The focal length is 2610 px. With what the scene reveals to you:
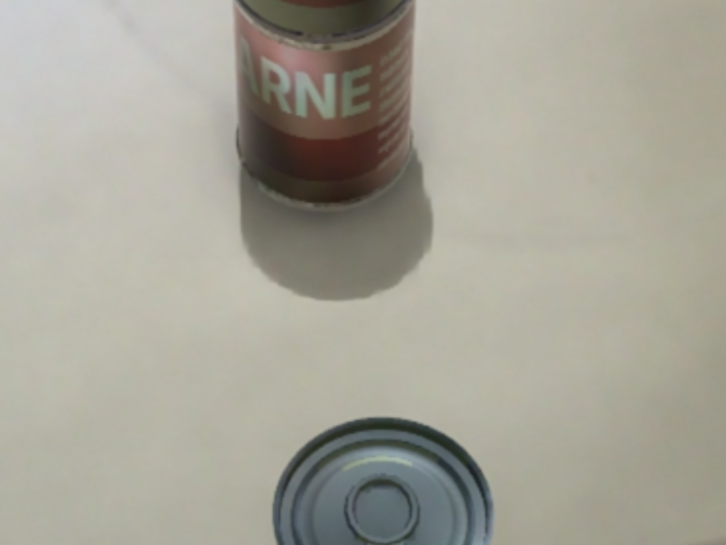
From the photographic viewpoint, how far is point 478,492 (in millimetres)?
640

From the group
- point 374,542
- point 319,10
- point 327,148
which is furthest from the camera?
point 327,148

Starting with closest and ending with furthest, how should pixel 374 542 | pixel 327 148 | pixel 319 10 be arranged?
pixel 374 542 → pixel 319 10 → pixel 327 148

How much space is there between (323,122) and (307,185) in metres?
0.032

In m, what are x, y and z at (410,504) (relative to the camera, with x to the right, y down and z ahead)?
(0.012, 0.056, 0.637)

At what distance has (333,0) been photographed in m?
0.698

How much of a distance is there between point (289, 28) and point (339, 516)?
0.479ft

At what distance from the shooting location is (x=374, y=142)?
2.488 ft

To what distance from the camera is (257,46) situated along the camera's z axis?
72.6 cm

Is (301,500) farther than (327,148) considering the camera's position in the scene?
No

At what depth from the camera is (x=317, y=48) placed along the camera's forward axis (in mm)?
714

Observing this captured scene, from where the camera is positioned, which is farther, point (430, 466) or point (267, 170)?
point (267, 170)

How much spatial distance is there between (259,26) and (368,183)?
7.7cm

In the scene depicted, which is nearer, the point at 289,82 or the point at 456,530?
the point at 456,530

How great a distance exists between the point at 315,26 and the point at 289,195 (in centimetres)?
8.2

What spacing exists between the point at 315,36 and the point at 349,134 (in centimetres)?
4.7

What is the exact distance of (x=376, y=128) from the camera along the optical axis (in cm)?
75.3

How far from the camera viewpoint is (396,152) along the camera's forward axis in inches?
30.46

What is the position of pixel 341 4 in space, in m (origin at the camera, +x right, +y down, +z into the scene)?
(-0.006, -0.072, 0.700)

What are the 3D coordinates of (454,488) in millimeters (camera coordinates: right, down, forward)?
(22, 53, 641)

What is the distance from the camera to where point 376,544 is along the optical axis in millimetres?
631

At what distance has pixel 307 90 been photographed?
731 millimetres

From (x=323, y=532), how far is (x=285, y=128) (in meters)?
0.155
